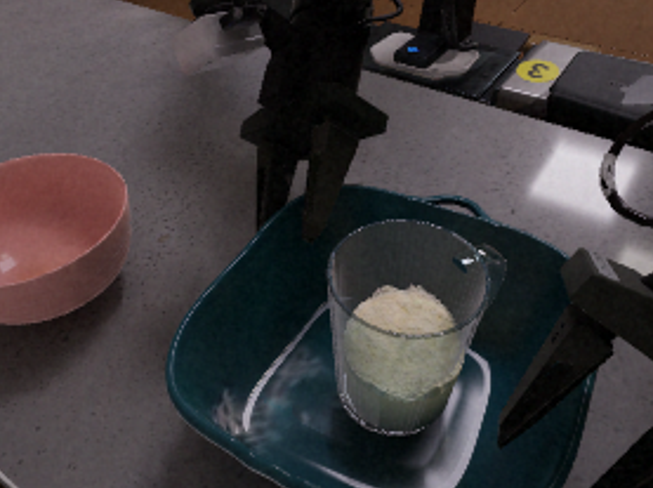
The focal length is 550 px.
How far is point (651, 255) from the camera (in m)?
0.44
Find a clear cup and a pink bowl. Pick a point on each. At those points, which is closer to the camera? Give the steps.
Clear cup: pixel (378, 371), depth ≈ 28.2 cm
Pink bowl: pixel (74, 234), depth ≈ 46.4 cm
Compare the depths: 28.2 < 46.4
Closer to the camera: clear cup
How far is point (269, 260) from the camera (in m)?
0.37
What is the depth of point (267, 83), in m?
0.37
